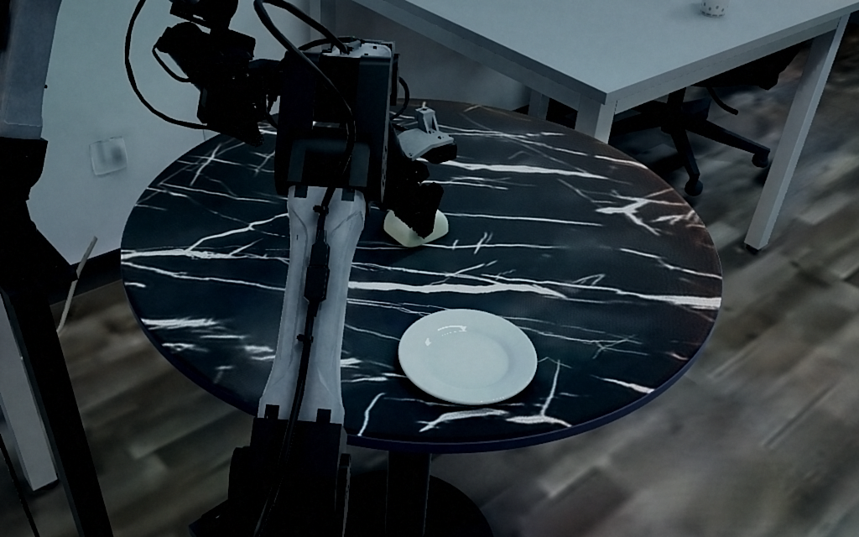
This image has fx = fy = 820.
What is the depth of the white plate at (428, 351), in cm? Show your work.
Real size ≈ 15.4 cm
Edge pixels: (398, 357), (536, 357)
Size in pixels = 536 − 398 = 138 px
Distance from the camera = focal length × real size / size in pixels = 820 × 15.4 / 138 = 91.5 cm
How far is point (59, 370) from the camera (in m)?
1.151
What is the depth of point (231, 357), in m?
0.907
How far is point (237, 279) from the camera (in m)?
1.020
